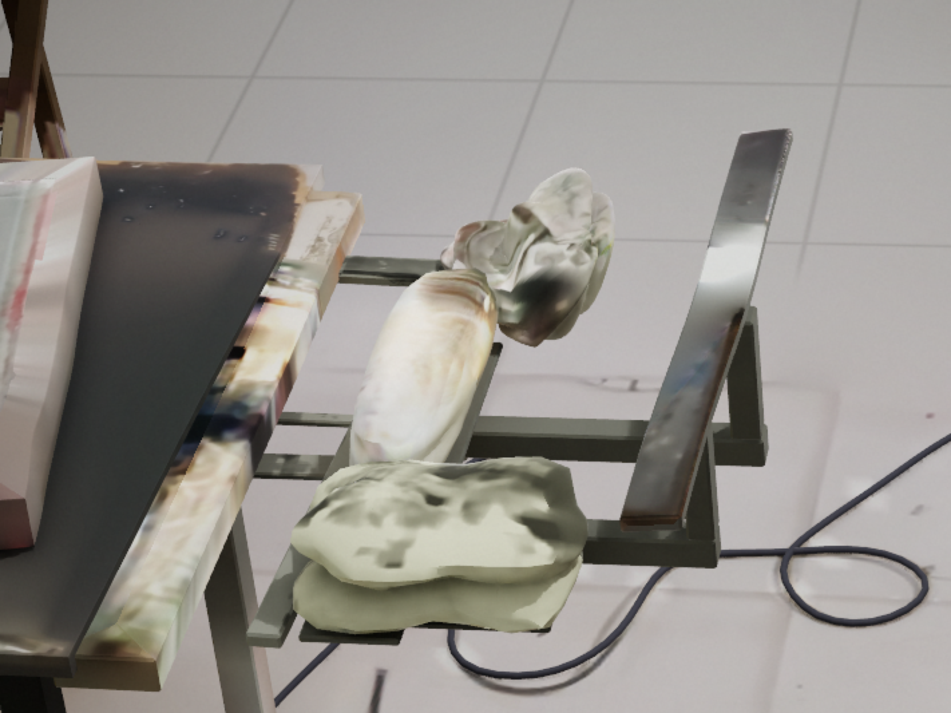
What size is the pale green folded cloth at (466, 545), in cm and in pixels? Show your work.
Physical size ≈ 19.8 cm
Edge pixels: (292, 545), (584, 545)
Apparent size = 584 - 292 = 292 px
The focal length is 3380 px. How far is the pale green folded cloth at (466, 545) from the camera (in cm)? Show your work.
Distance = focal length · physical size / apparent size = 3380 · 19.8 / 292 = 229.2 cm
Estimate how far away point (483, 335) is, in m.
2.502
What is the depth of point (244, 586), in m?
2.880
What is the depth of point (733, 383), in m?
2.431
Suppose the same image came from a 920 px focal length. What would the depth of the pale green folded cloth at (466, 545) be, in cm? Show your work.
Distance = focal length · physical size / apparent size = 920 · 19.8 / 292 = 62.4 cm
